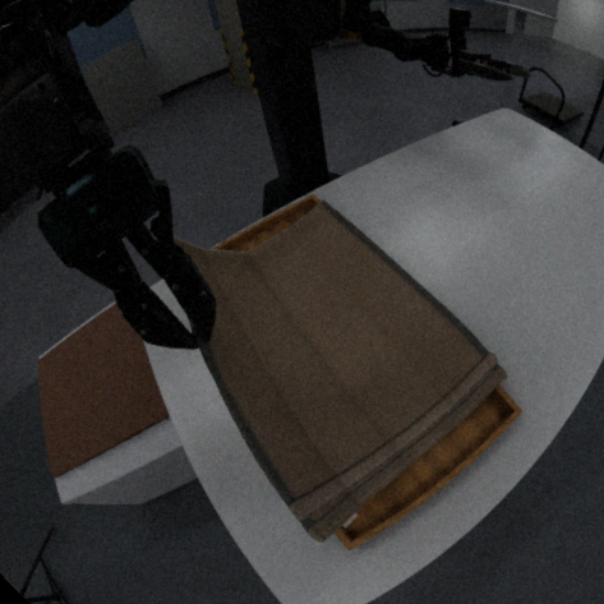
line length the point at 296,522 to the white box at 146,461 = 59cm.
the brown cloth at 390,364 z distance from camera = 37cm.
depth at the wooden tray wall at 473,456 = 28cm.
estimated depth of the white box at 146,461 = 68cm.
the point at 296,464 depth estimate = 25cm.
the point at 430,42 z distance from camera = 49cm.
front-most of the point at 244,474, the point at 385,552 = The point at 385,552.
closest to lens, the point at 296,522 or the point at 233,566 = The point at 296,522.
